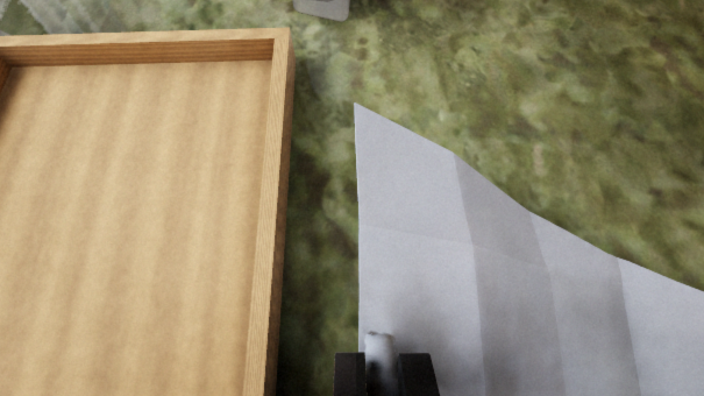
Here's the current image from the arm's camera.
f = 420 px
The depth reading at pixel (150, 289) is 19.3 centimetres.
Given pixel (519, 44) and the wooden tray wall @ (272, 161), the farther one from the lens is pixel (519, 44).
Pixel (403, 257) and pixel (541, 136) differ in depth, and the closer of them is pixel (403, 257).
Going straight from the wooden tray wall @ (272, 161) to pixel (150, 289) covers 8.2 centimetres.
